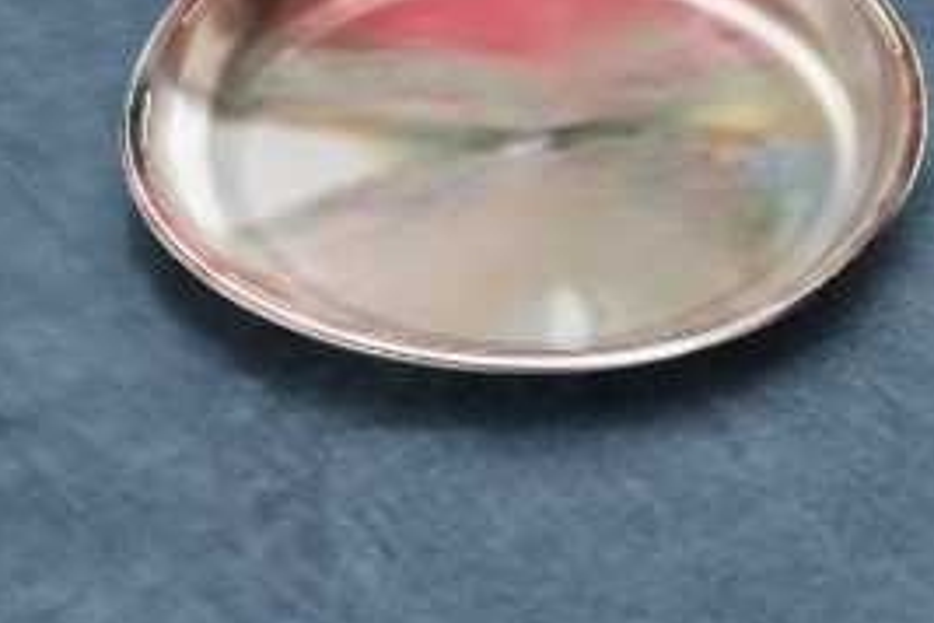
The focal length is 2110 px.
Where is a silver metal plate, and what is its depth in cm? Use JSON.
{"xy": [460, 40], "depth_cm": 38.1}
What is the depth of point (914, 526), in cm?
29.8
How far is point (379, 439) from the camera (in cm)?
30.5
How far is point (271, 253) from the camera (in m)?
0.334
